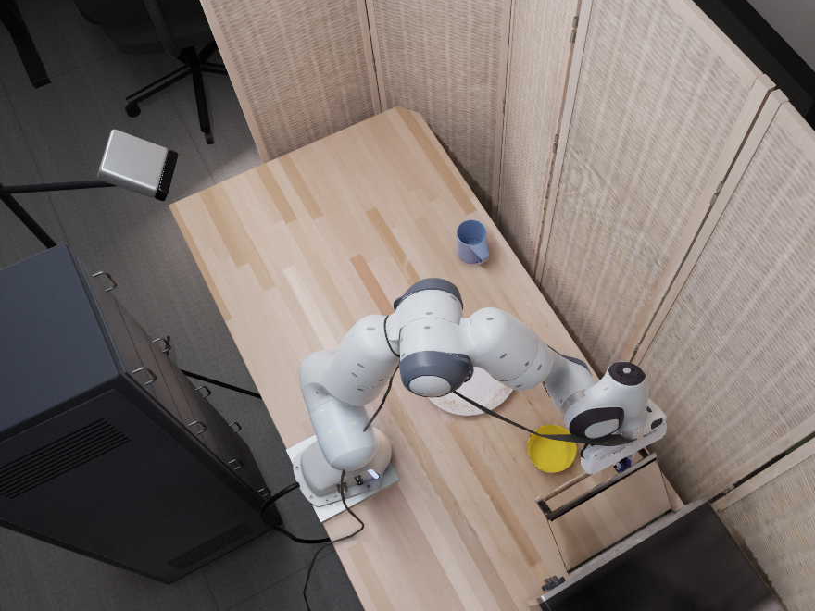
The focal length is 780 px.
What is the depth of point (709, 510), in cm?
161.0
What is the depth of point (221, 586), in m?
2.507
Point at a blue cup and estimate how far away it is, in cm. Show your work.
Position in the image: (472, 249)
Opposite edges: (472, 219), (472, 263)
Apparent span = 263 − 219 = 44 px
Real span ≈ 11.9 cm
Distance = focal length × real span / apparent span = 780 × 11.9 / 44 = 211.0 cm
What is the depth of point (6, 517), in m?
1.548
